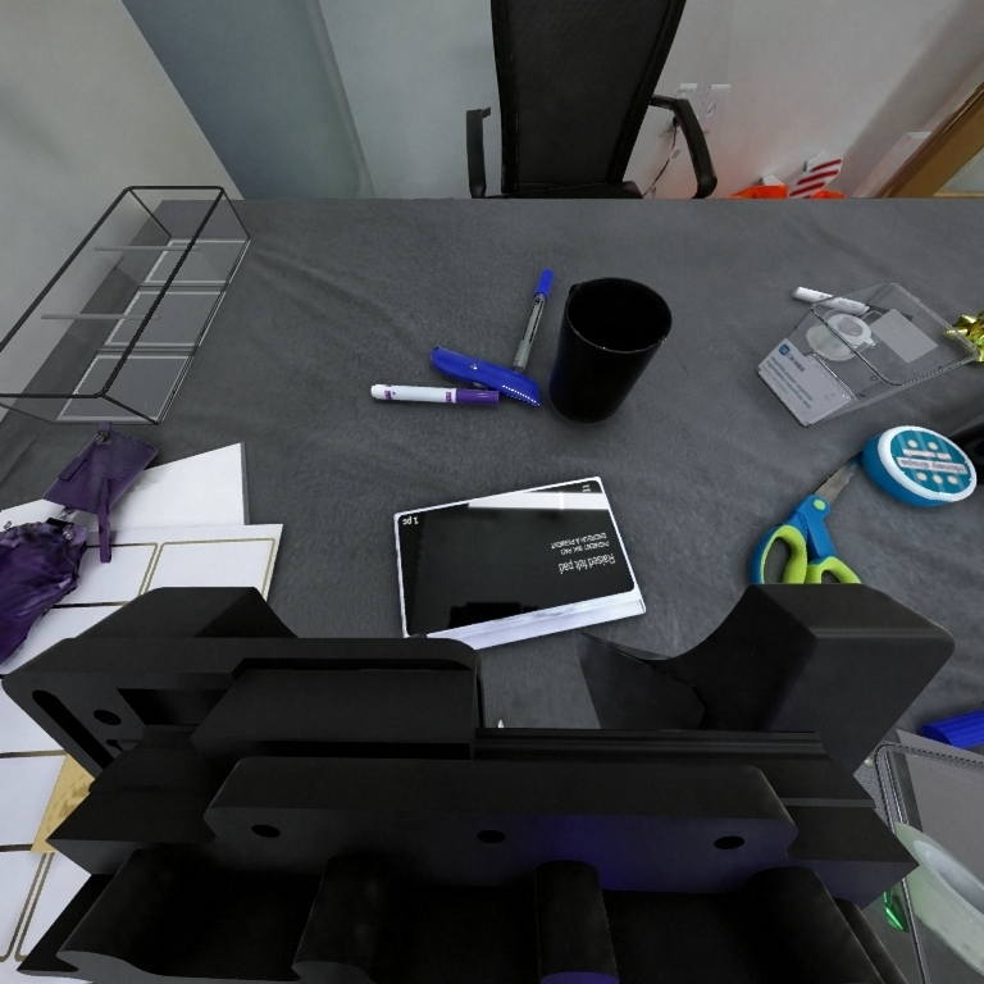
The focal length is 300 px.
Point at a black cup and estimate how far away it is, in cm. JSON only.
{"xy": [592, 352], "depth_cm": 22.9}
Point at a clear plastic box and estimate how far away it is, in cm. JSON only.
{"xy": [901, 344], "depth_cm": 29.0}
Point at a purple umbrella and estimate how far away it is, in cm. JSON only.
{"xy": [53, 559], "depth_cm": 24.3}
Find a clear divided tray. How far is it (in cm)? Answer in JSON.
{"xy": [106, 328], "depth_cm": 33.1}
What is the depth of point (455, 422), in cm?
32.5
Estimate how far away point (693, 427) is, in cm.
31.9
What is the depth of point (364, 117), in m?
1.186
